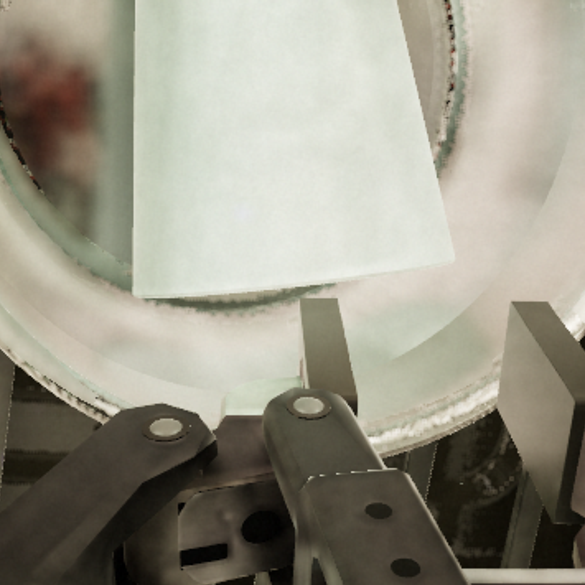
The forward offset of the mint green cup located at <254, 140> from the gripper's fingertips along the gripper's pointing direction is 0.068m.
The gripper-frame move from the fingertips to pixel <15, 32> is 0.098m to the left, 0.039m up and 0.133m forward.
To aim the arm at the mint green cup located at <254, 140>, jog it 0.029m to the left and 0.022m up.
